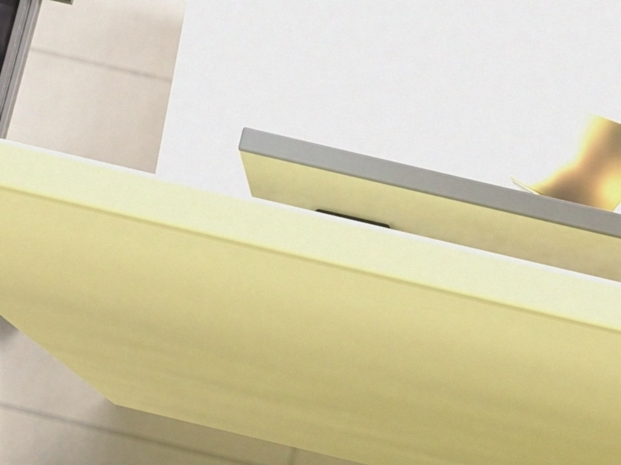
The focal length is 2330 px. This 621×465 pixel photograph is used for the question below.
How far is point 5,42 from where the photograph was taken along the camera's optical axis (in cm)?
255.3

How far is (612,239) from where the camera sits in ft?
7.10

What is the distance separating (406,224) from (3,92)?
48.5 centimetres

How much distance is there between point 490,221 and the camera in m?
2.23

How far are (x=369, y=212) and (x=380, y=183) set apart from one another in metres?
0.17

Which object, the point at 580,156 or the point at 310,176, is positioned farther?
the point at 580,156

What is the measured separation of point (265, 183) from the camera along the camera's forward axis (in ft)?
7.59

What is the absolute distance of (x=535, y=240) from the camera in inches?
89.19

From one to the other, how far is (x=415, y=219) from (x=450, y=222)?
46 mm

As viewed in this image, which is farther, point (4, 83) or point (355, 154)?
point (4, 83)

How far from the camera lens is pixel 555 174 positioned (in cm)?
252.2

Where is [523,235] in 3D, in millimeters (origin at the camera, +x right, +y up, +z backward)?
(206, -3, -2258)

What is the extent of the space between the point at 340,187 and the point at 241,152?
116mm

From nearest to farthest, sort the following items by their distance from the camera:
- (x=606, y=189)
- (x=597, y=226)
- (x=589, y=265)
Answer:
(x=597, y=226)
(x=589, y=265)
(x=606, y=189)

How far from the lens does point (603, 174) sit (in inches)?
99.26

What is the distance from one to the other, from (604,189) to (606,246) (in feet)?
1.05

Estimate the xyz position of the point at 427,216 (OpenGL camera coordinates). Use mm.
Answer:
(115, 16, -2280)

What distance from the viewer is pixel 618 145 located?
2.53 m

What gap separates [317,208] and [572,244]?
289 millimetres

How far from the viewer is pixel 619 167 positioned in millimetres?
2522

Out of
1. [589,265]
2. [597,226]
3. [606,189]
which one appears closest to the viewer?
[597,226]

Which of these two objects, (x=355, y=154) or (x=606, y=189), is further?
(x=606, y=189)

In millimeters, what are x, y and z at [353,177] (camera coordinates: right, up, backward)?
(40, 52, -2166)
